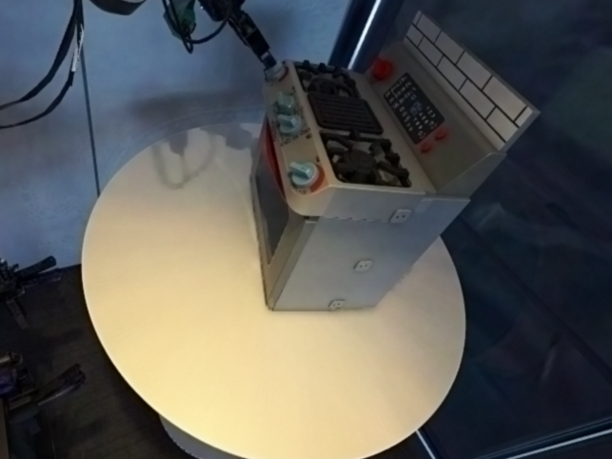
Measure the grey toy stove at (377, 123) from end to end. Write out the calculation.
Physical size ≈ 53.9 cm
Edges: (261, 257), (453, 36)
Size in pixels = √((453 - 261)² + (257 - 36)²) = 293 px
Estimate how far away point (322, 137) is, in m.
0.57
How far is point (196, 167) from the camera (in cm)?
98.3
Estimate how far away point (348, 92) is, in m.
0.69
